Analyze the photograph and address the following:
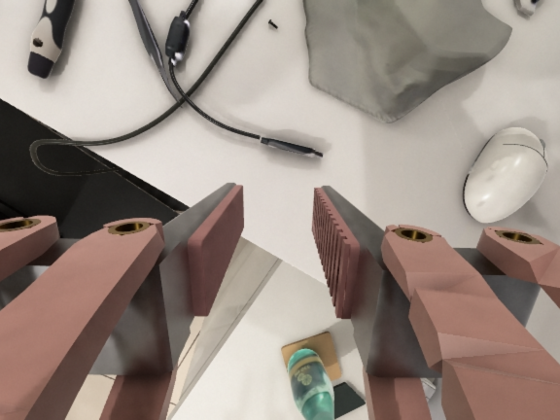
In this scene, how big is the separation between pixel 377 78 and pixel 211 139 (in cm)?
16.8

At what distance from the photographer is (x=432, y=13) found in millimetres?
241

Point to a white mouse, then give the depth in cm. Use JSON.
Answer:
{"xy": [495, 184], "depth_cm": 23.8}

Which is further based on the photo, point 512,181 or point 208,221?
point 512,181

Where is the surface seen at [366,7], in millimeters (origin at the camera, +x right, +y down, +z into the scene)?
(81, -189, 232)

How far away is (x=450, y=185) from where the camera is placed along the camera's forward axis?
0.26 metres

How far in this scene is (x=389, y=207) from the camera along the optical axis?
0.25 meters

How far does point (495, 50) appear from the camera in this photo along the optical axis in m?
0.22

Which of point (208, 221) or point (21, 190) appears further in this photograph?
point (21, 190)

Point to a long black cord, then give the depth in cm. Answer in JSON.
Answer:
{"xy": [162, 117], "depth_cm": 21.4}

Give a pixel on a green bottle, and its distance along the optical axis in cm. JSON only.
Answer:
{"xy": [316, 405], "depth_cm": 35.9}

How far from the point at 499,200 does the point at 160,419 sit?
312 mm

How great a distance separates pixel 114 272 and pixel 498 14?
0.40 meters

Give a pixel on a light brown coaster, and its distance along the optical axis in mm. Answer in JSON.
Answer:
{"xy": [322, 347], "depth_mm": 480}

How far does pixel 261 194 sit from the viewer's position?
0.24m

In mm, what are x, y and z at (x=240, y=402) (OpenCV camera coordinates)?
(-72, 362, 473)

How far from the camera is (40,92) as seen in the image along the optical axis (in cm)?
20.8

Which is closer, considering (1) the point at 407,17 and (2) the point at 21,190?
(1) the point at 407,17

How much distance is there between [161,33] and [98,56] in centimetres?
5.4

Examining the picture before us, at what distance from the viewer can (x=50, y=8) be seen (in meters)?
0.19

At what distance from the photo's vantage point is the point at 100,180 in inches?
24.74
